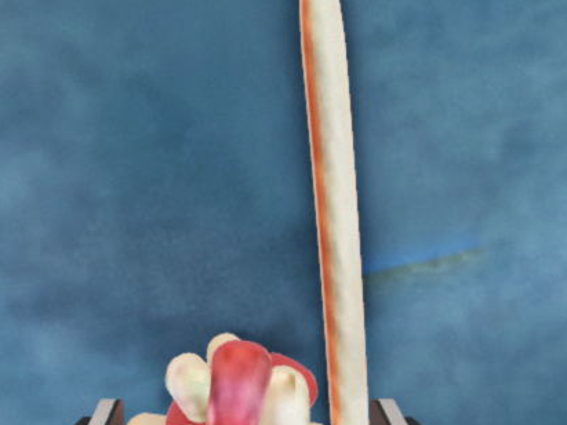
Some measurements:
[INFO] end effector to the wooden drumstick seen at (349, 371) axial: 1.0 centimetres
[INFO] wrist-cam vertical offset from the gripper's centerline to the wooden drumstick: up: 0.8 centimetres
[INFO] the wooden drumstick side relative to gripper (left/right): right
